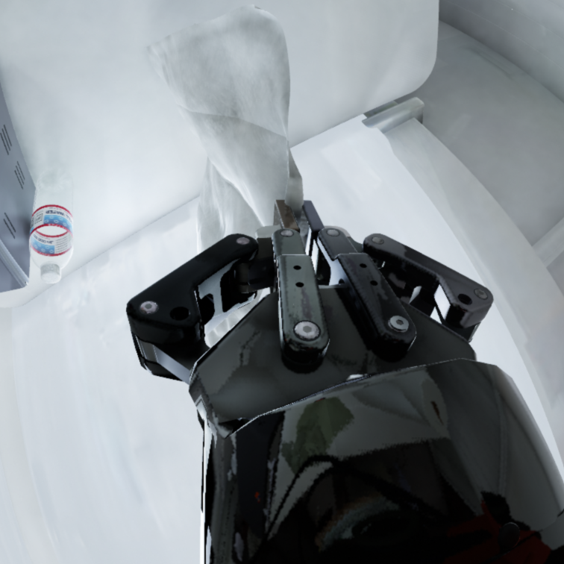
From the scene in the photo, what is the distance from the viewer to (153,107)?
0.372 metres

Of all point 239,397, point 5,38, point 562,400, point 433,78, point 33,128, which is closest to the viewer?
point 239,397

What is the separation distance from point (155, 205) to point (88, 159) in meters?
0.170

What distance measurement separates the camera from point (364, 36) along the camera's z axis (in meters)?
0.399

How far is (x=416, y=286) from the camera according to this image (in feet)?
0.375

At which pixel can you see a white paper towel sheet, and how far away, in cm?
[236, 85], 17.2 cm

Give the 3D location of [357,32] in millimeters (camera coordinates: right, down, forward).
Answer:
(141, -405, 387)

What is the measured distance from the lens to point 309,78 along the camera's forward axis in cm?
44.1

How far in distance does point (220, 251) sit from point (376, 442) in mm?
88

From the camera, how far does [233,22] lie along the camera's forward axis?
0.126 meters

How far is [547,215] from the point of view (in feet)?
1.570

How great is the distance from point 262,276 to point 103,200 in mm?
485

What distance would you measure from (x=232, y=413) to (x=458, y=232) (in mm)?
543

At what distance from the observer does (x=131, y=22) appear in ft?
0.820

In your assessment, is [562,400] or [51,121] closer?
[51,121]

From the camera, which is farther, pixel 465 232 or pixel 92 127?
pixel 465 232

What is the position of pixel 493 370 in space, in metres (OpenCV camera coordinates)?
(0.037, 0.016, 0.044)

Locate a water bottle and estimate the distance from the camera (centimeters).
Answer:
[54,212], 32.3 centimeters

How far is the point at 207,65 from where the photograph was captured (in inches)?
6.89
